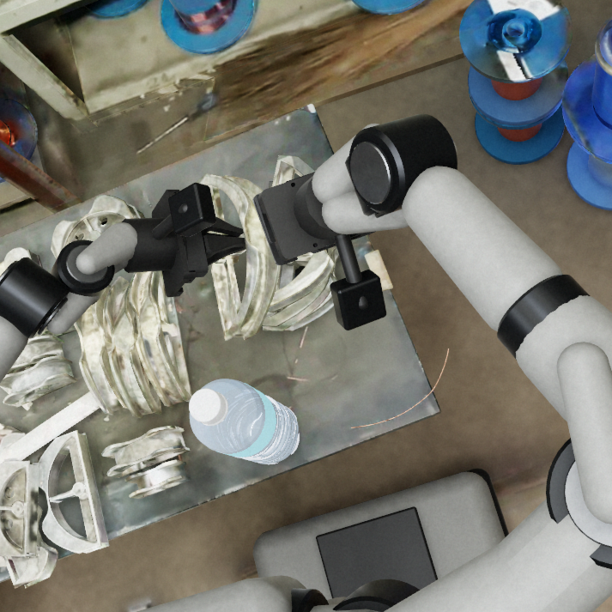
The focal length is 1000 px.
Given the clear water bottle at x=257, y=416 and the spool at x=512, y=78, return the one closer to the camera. the clear water bottle
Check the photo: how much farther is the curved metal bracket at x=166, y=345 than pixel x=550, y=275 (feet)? 1.8 ft
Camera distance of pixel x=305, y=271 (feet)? 3.8 ft
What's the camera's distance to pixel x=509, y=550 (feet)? 2.0 ft
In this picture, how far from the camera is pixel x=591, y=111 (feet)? 5.9 ft
